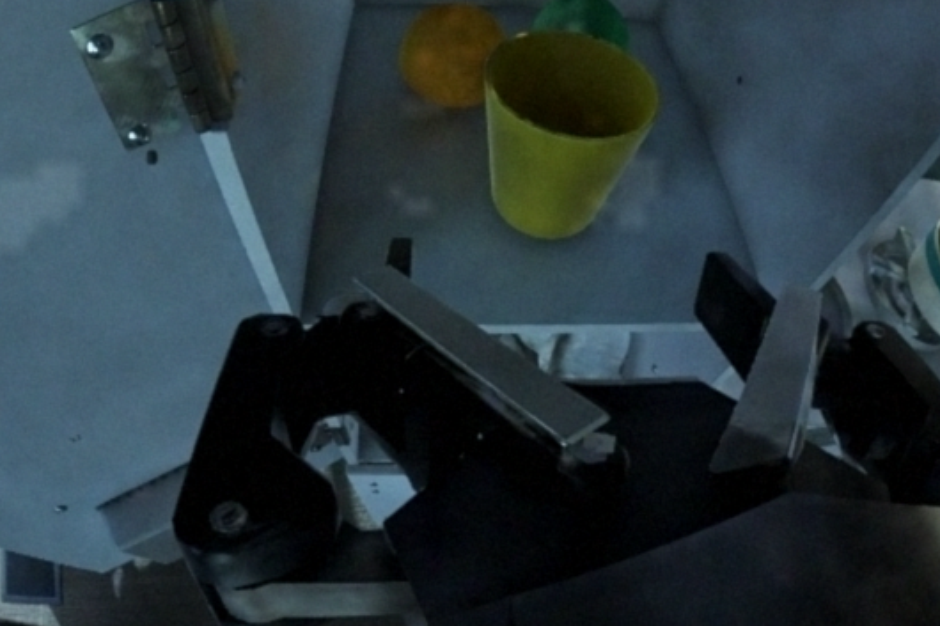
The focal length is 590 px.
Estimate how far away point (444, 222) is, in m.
0.297
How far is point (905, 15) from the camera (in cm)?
16.6
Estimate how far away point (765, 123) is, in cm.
28.1
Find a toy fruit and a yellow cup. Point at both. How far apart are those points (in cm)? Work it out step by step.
Toy fruit: at (449, 68), depth ≈ 29.8 cm
Yellow cup: at (538, 135), depth ≈ 22.0 cm
Difference across the image ≈ 7.1 cm
Depth difference = 29.8 - 22.0 = 7.8 cm
Straight-line distance = √(difference across the image² + depth difference²) = √(7.1² + 7.8²) = 10.5 cm
